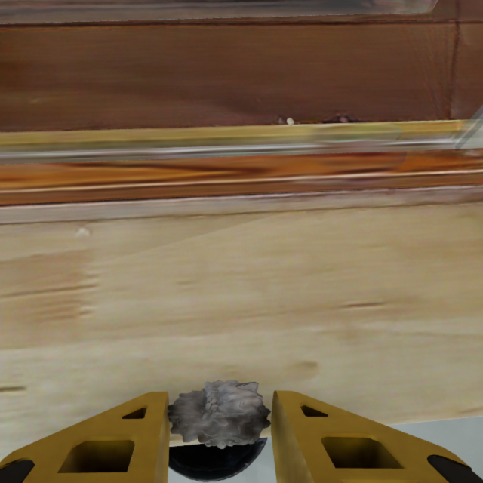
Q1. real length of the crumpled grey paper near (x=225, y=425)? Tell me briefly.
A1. close to 2.4 centimeters

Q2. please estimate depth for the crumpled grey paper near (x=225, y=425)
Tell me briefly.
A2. Roughly 8.0 centimeters.

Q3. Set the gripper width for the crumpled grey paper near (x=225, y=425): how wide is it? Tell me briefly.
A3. Somewhere near 1.5 centimeters.

